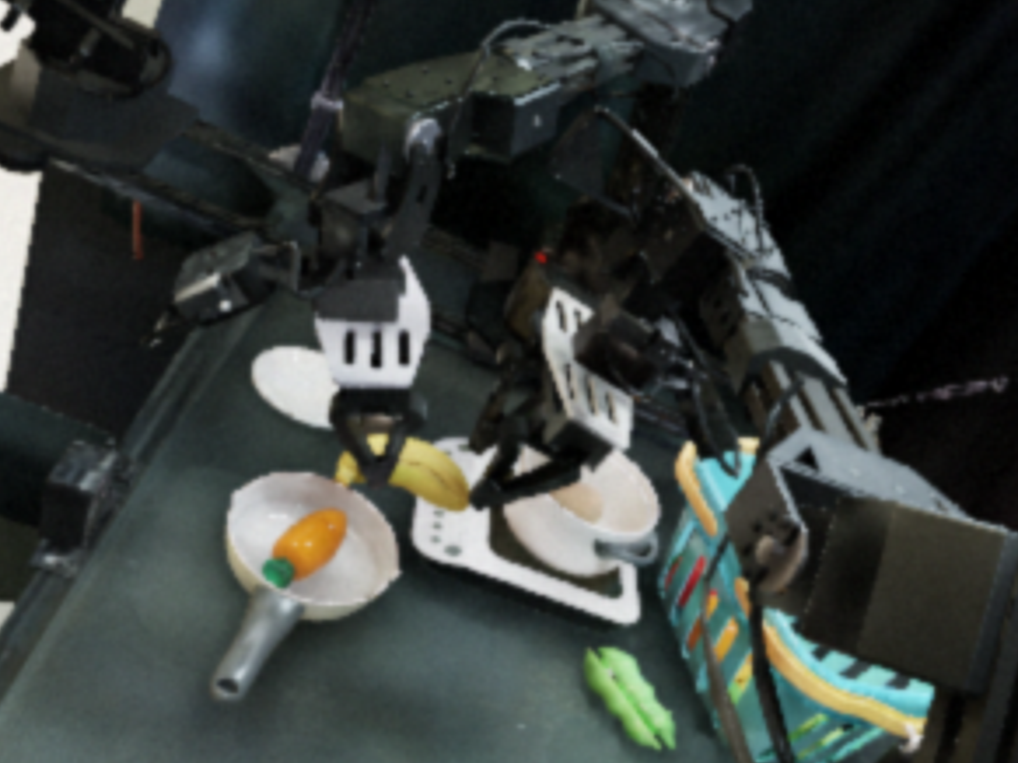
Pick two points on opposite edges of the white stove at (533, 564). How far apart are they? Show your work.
Real span ≈ 18.1 cm
Endpoints: (413, 520), (635, 602)
Apparent span = sqrt((635 - 413)^2 + (602 - 520)^2) = 237 px
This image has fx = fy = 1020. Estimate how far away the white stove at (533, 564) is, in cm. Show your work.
Distance from the camera = focal length * real span / apparent span = 1020 * 18.1 / 237 = 77.9 cm
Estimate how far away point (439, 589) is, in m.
0.742
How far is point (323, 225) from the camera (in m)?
0.548
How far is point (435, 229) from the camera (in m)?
1.170
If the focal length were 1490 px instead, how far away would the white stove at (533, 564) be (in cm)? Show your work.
Distance from the camera = focal length * real span / apparent span = 1490 * 18.1 / 237 = 113.8 cm
